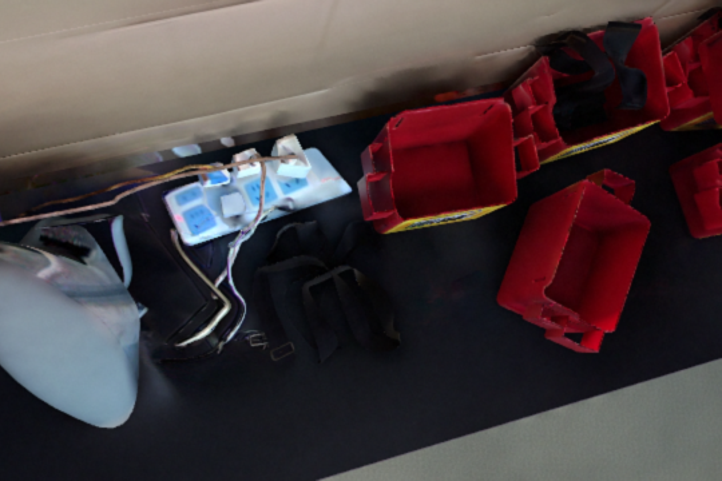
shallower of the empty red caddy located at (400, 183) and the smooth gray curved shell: the smooth gray curved shell
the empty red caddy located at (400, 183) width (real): 21.7 cm
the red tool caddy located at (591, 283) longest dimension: 22.0 cm
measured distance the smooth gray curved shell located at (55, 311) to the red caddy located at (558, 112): 65.0 cm
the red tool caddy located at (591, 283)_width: 14.9 cm
